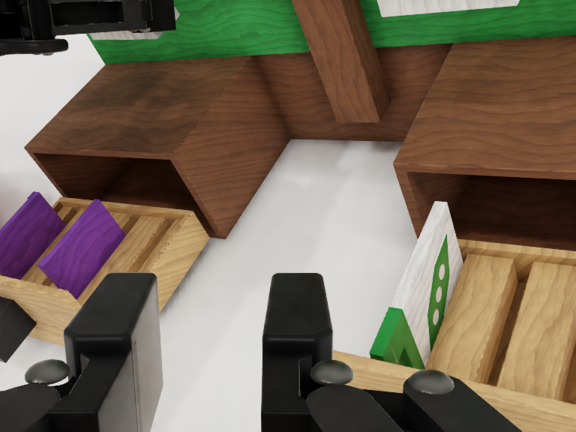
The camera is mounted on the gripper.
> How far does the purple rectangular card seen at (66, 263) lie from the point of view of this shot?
about 33 centimetres
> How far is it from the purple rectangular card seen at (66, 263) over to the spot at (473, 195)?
about 21 centimetres
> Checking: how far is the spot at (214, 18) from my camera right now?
about 36 centimetres
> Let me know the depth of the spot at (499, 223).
about 30 centimetres
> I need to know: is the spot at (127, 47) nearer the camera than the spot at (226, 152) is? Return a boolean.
false
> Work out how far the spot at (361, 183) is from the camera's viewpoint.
about 36 centimetres
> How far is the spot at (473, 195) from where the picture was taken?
about 32 centimetres
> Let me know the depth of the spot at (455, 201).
about 31 centimetres
